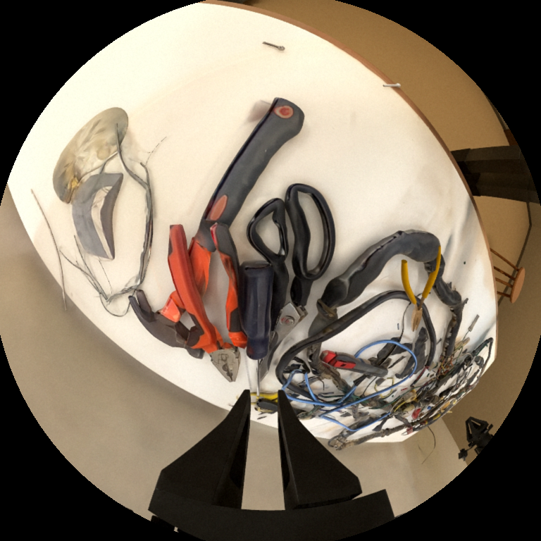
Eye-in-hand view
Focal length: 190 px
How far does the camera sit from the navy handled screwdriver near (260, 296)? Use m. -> roughly 0.160 m
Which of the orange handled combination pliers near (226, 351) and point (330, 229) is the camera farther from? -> the orange handled combination pliers near (226, 351)
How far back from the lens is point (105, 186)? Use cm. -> roughly 14.0 cm
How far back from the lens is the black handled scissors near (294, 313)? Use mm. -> roughly 190 mm
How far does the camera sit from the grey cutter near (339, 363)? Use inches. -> roughly 8.3 in
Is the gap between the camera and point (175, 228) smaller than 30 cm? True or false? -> true
